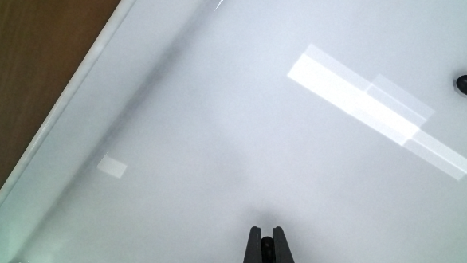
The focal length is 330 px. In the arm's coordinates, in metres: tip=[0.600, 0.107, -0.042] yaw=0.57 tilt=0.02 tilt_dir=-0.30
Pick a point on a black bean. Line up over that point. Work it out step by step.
Black bean: at (465, 83)
Where the gripper would land: (263, 194)
Offset right in the image ≈ 0.062 m
Offset up in the image ≈ 0.047 m
Image right, in the arm's axes = (cos(yaw), sin(yaw)) = (cos(0.57), sin(0.57)) = (0.842, 0.540)
Image up, in the arm's axes = (-sin(yaw), cos(yaw)) = (-0.540, 0.842)
Move = offset right × image right + offset up × image up = 0.062 × (0.842, 0.540) + 0.047 × (-0.540, 0.842) = (0.027, 0.073) m
Goal = tip + move = (0.600, 0.107) + (0.027, 0.073) = (0.627, 0.180) m
Distance to move = √(0.027² + 0.073²) = 0.078 m
Lined up already (within 0.02 m)? 0.078 ≥ 0.02, so no
